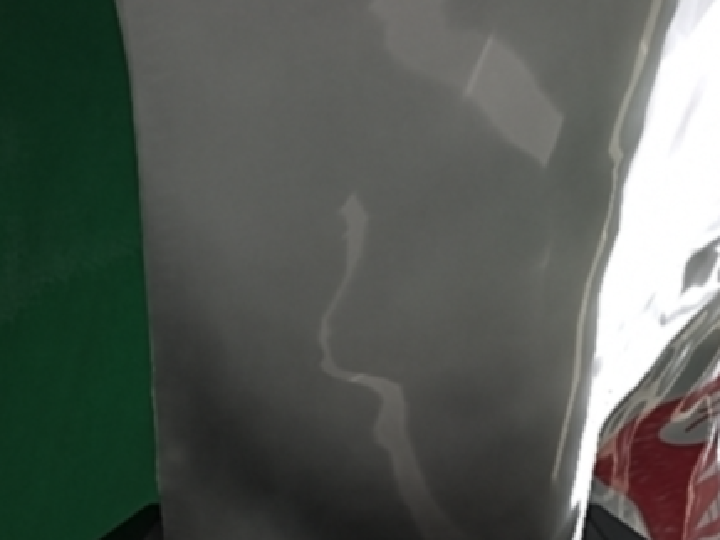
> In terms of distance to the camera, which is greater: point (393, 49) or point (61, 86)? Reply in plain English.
That would be point (61, 86).
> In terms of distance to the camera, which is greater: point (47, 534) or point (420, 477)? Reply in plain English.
That would be point (47, 534).
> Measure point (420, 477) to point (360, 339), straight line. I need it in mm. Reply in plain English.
Best guess: 23mm.
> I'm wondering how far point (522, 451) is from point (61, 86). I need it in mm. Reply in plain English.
Around 248mm, point to point.
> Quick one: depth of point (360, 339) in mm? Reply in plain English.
Approximately 81mm.
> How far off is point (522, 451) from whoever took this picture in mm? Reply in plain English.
Close to 87mm.
